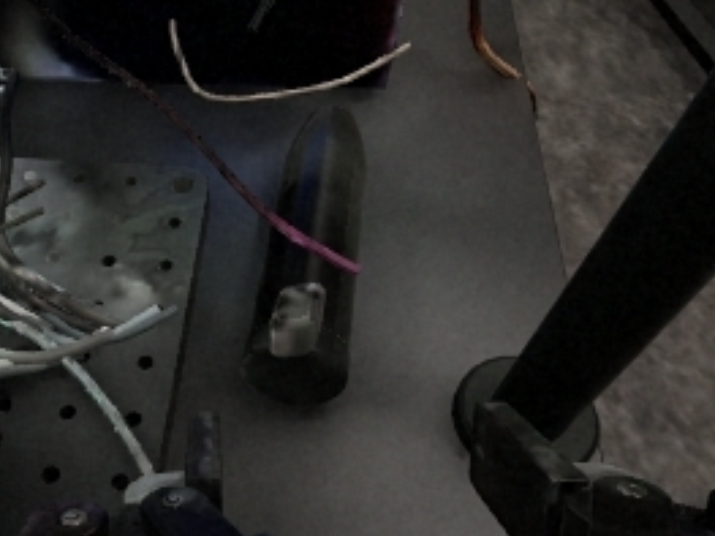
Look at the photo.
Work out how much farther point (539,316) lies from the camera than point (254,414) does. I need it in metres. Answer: 0.053
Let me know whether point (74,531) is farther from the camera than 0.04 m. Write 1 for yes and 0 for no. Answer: 1
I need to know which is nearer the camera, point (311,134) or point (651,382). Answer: point (311,134)
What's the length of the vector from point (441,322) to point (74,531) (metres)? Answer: 0.223
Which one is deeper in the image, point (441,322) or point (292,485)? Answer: point (441,322)
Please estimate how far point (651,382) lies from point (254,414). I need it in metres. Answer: 1.262
